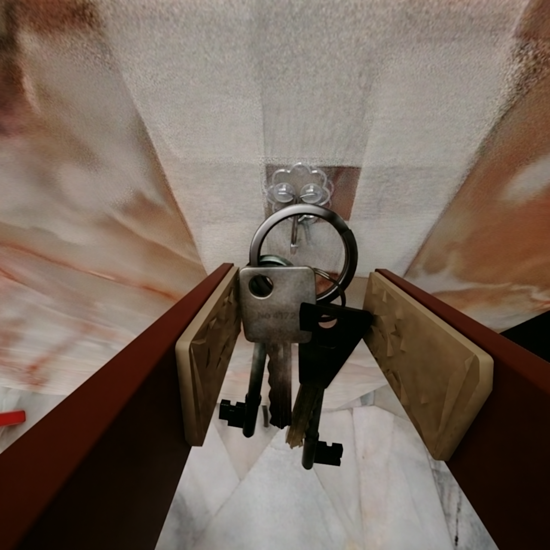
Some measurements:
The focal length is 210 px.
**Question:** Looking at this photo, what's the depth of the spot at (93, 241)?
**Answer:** ~0.103 m

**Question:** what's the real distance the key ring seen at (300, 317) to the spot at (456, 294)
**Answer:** ~0.121 m

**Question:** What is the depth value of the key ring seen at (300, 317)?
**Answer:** ~0.061 m

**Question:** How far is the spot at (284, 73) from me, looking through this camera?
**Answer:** ~0.052 m

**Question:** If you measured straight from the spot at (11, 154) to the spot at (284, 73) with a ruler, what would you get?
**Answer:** ~0.094 m

